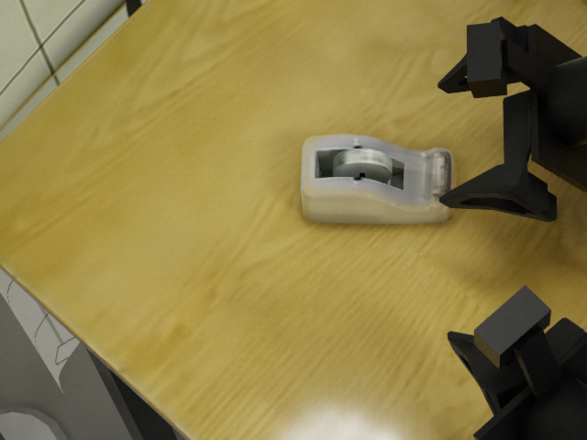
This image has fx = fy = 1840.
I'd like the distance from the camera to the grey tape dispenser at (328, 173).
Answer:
1.42 m
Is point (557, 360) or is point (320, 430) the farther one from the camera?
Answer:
Point (320, 430)
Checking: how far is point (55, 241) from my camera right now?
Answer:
1.42 m
